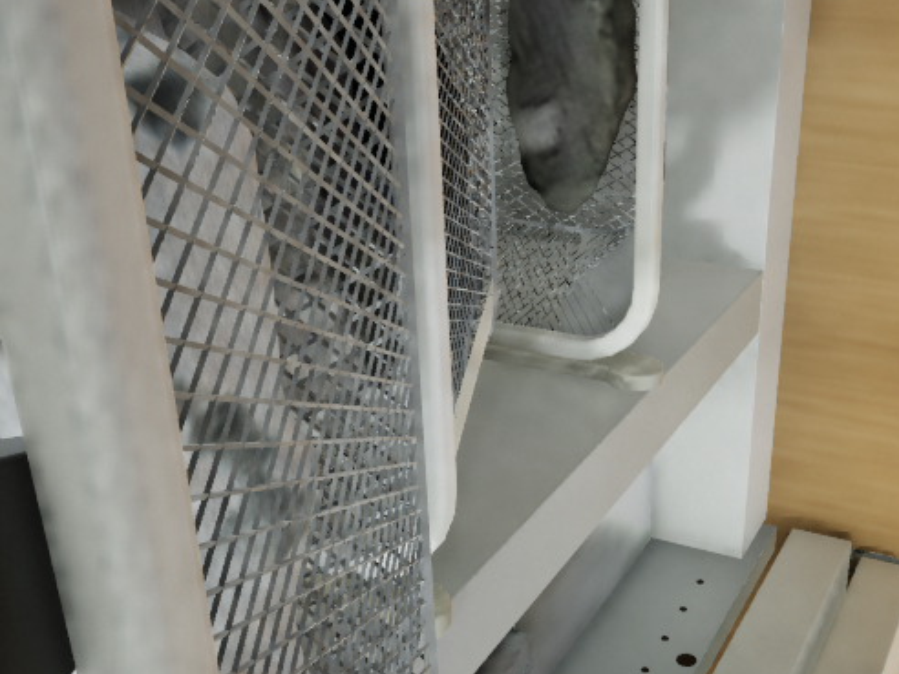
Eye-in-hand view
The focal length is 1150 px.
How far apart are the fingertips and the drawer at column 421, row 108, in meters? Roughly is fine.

approximately 0.20 m

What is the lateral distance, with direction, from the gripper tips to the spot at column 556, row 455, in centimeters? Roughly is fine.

left: 1 cm

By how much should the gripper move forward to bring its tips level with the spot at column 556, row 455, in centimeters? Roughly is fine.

approximately 30 cm

